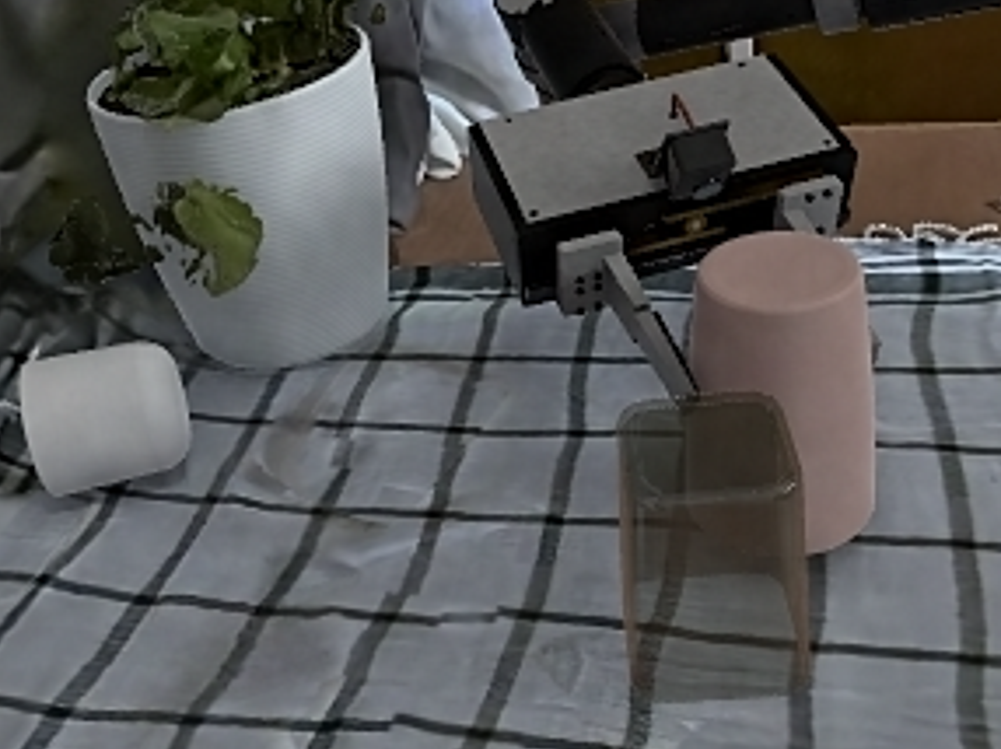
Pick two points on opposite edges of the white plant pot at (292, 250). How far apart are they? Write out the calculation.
Physical span: about 14.8 cm
Opposite edges: (88, 99), (370, 59)
Apparent span = sqrt((370 - 88)^2 + (99 - 59)^2) = 285 px
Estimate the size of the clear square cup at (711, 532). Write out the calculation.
Physical span: about 10.8 cm
Opposite edges: (706, 392), (719, 699)
Apparent span = sqrt((719 - 706)^2 + (699 - 392)^2) = 307 px
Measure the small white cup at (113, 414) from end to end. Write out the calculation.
Physical span: about 7.5 cm
Opposite edges: (24, 432), (185, 400)
Apparent span = sqrt((185 - 24)^2 + (432 - 400)^2) = 164 px
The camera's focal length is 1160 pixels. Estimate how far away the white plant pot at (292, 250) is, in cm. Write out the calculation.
Depth = focal length * physical span / apparent span = 1160 * 14.8 / 285 = 60.2 cm
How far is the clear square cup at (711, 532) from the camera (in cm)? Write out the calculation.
Depth = focal length * physical span / apparent span = 1160 * 10.8 / 307 = 40.8 cm
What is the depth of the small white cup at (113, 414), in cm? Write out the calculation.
Depth = focal length * physical span / apparent span = 1160 * 7.5 / 164 = 53.0 cm
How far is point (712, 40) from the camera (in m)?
0.628
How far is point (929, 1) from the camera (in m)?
0.568
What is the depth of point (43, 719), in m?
0.449
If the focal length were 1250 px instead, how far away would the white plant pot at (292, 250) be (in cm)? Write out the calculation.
Depth = focal length * physical span / apparent span = 1250 * 14.8 / 285 = 64.9 cm
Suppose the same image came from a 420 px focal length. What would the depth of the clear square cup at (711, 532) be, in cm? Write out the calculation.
Depth = focal length * physical span / apparent span = 420 * 10.8 / 307 = 14.8 cm
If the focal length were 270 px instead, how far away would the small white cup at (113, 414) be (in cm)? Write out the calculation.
Depth = focal length * physical span / apparent span = 270 * 7.5 / 164 = 12.3 cm
